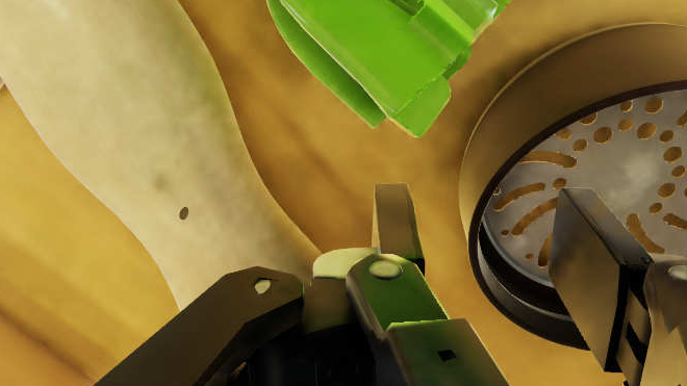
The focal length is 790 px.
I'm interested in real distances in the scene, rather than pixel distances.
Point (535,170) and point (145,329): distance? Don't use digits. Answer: twelve centimetres
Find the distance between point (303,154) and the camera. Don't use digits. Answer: nineteen centimetres
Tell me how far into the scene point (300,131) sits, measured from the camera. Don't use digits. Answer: nineteen centimetres
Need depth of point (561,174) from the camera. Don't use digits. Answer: twenty centimetres
